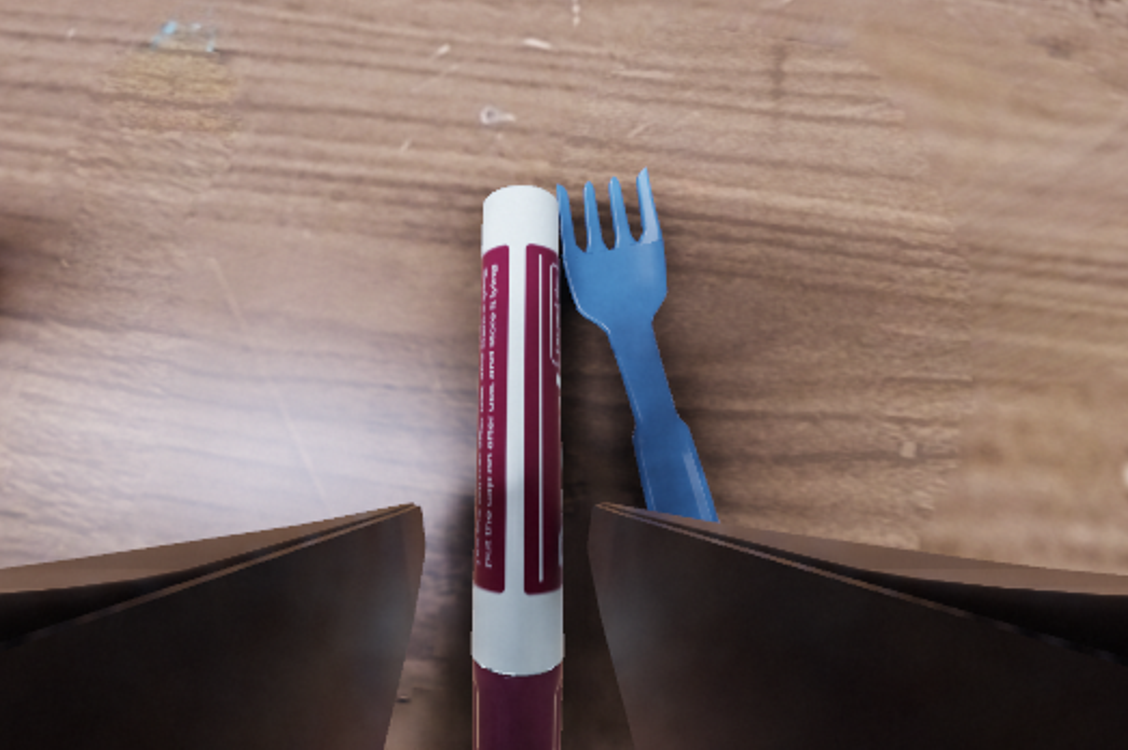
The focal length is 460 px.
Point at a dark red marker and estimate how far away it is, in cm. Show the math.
Pixel: (512, 565)
Opposite edges: (517, 185), (517, 674)
Size in the image = 674 - 185 = 489 px
Actual size ≈ 9.1 cm
Depth = focal length * actual size / size in the image = 460 * 9.1 / 489 = 8.6 cm
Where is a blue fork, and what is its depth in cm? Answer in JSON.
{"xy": [607, 300], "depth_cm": 10.6}
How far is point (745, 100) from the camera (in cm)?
11.9
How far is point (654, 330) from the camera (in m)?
0.11
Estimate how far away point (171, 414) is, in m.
0.10
